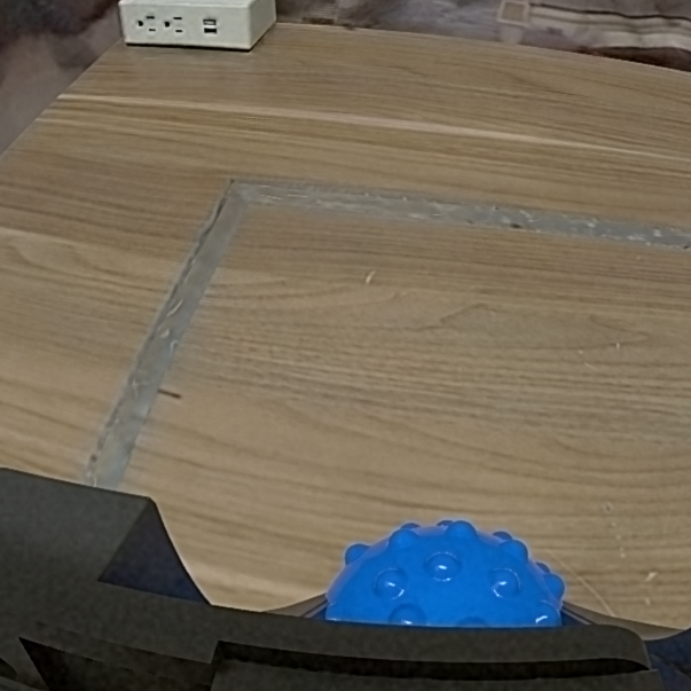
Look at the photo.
1. dist the white box @ (x=187, y=24) to the spot at (x=489, y=440) (m)?
about 0.466 m
2. dist the spot at (x=301, y=204) to the spot at (x=319, y=246) (m)?
about 0.042 m
3. dist the spot at (x=509, y=138) to the spot at (x=519, y=272) (m)?
about 0.143 m
4. dist the spot at (x=452, y=287) to the spot at (x=338, y=39) (m)?
about 0.331 m
5. the camera and the white box @ (x=187, y=24) more than 0.36 m apart? Answer yes or no.
yes
